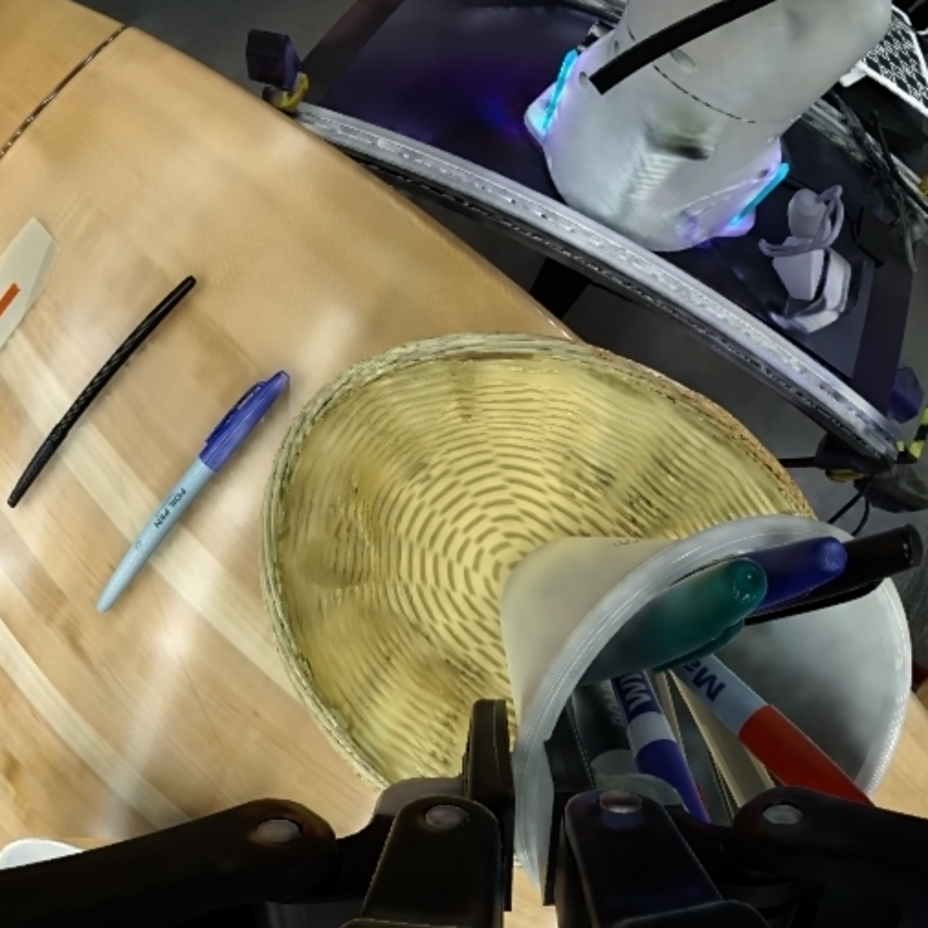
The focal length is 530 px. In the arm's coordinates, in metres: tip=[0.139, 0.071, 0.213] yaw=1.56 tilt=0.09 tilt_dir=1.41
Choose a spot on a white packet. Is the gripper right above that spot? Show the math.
White packet: at (21, 259)
Where the gripper would land: (480, 609)
Gap right in the image: about -0.259 m
Gap up in the image: about 0.176 m
Image right, in the arm's axes = (cos(yaw), sin(yaw)) = (cos(1.56), sin(1.56)) = (0.011, 1.000)
Image up, in the arm's axes = (-sin(yaw), cos(yaw)) = (-1.000, 0.011)
Move = gap right * image right + gap up * image up = -0.259 * (0.011, 1.000) + 0.176 * (-1.000, 0.011) = (-0.179, -0.257) m
New position = tip + move = (0.139, 0.071) + (-0.179, -0.257) = (-0.040, -0.186) m
Length of the move = sqrt((-0.179)^2 + (-0.257)^2) = 0.313 m
Lined up (within 0.02 m)? 0.313 >= 0.02, so no
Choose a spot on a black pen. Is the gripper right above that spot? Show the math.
Black pen: at (182, 288)
Where the gripper would land: (480, 609)
Gap right in the image: about -0.137 m
Gap up in the image: about 0.141 m
Image right, in the arm's axes = (cos(yaw), sin(yaw)) = (cos(1.56), sin(1.56)) = (0.011, 1.000)
Image up, in the arm's axes = (-sin(yaw), cos(yaw)) = (-1.000, 0.011)
Move = gap right * image right + gap up * image up = -0.137 * (0.011, 1.000) + 0.141 * (-1.000, 0.011) = (-0.143, -0.135) m
New position = tip + move = (0.139, 0.071) + (-0.143, -0.135) = (-0.004, -0.064) m
Length of the move = sqrt((-0.143)^2 + (-0.135)^2) = 0.197 m
Lined up (within 0.02 m)? 0.197 >= 0.02, so no
